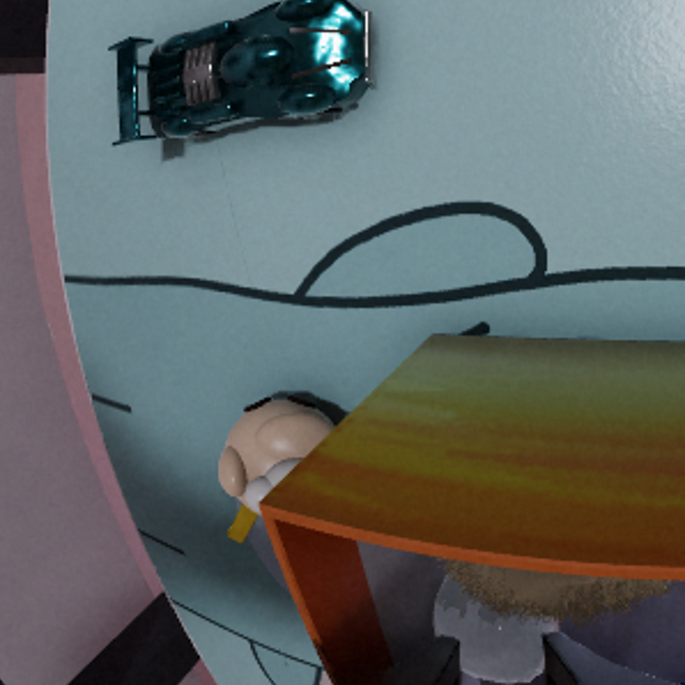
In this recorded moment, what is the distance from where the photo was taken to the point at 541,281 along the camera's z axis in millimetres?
108

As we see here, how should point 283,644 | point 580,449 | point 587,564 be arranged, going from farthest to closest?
point 283,644, point 580,449, point 587,564

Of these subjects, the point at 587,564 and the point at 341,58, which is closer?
the point at 587,564

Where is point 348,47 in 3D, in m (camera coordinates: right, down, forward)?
(-0.002, -0.064, 0.105)

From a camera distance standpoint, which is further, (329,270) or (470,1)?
(329,270)

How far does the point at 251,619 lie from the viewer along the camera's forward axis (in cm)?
23.2

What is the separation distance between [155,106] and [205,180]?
26 millimetres

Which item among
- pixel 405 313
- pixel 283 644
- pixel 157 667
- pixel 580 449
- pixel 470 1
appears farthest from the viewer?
pixel 157 667

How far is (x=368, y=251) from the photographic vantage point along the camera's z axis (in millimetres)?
127

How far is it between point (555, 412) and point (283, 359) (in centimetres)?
8.9

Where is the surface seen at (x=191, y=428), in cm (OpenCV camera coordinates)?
(-5.6, 3.2, 19.1)

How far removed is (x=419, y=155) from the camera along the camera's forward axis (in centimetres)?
11.1

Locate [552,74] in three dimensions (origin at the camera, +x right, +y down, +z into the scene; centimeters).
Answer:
(4.0, -5.4, 9.0)

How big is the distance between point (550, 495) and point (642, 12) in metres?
0.091

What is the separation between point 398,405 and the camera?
9.3cm

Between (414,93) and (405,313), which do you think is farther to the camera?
(405,313)

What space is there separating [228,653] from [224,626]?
0.033 m

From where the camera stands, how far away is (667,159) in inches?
3.33

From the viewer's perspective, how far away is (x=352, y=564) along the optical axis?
0.090 meters

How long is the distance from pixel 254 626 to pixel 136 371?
133 mm

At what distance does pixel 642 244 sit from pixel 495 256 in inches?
1.27

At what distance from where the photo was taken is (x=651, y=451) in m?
0.064

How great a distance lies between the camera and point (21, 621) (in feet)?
2.008
